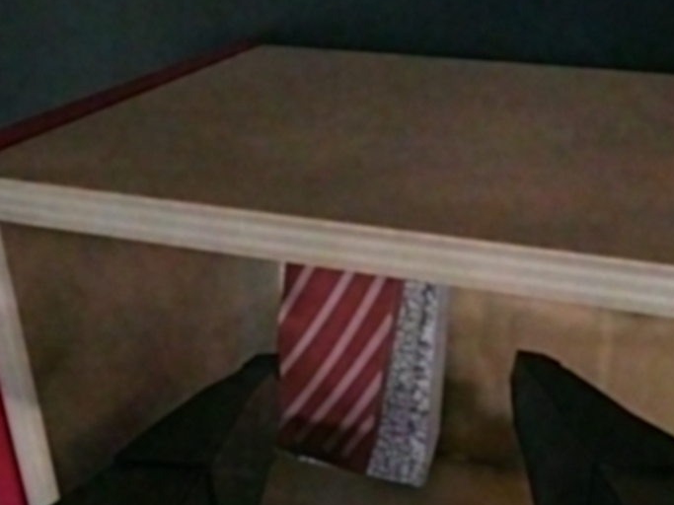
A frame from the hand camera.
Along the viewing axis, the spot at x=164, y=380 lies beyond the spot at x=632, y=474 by 40 mm.
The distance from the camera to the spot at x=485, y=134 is 96 mm.
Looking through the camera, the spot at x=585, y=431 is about 97 mm away.
